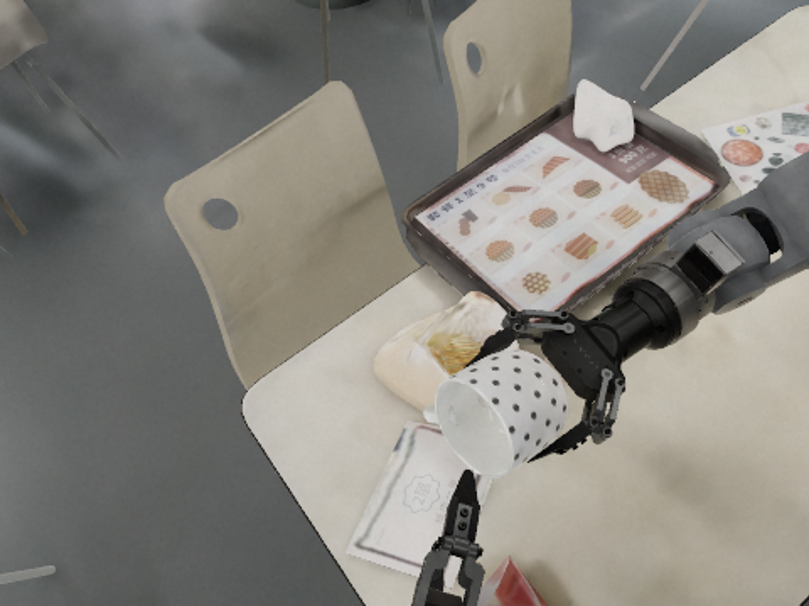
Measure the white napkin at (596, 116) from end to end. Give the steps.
Physical span: about 10.3 cm
Opposite edges: (574, 105), (633, 136)
Span in the image = sqrt((633 - 574)^2 + (136 - 105)^2) = 67 px
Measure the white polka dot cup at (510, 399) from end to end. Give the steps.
Physical span: about 11.3 cm
Opposite edges: (453, 449), (549, 367)
Span in the image = sqrt((549 - 453)^2 + (449 - 367)^2) = 126 px
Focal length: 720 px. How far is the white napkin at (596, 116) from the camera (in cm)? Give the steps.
Distance = focal length * physical span / span in the image = 720 * 10.3 / 67 = 110.7 cm
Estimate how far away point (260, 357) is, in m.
1.292
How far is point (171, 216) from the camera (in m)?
1.013
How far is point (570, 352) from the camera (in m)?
0.638
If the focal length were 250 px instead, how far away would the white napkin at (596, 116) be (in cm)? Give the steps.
Distance = focal length * physical span / span in the image = 250 * 10.3 / 67 = 38.4 cm
